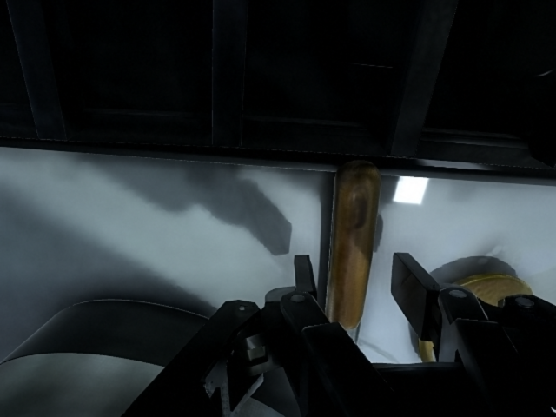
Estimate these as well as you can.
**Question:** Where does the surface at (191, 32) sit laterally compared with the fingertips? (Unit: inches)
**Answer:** left: 3 in

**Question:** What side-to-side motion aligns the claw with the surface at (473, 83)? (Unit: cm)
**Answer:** right: 6 cm

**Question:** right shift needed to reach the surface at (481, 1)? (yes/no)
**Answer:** yes

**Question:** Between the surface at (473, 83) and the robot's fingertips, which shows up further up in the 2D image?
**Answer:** the surface at (473, 83)

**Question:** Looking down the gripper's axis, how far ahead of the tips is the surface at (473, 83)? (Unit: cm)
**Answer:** 2 cm

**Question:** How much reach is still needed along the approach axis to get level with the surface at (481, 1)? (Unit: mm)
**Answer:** 15 mm

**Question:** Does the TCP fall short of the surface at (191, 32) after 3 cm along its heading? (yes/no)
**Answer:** no

